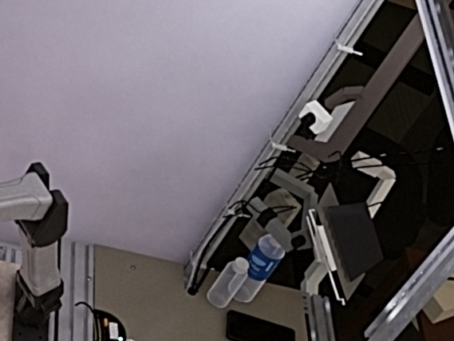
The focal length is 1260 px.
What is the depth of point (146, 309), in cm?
257.0
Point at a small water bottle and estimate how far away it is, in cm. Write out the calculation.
Location: (230, 273)
Edge pixels: (219, 275), (238, 288)
Span in the image = sqrt((238 - 219)**2 + (288 - 275)**2) = 23 px
True span ~ 4.8 cm
Distance = focal length * true span / span in the image = 1260 * 4.8 / 23 = 263.0 cm
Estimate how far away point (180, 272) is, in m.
2.684
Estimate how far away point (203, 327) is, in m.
2.608
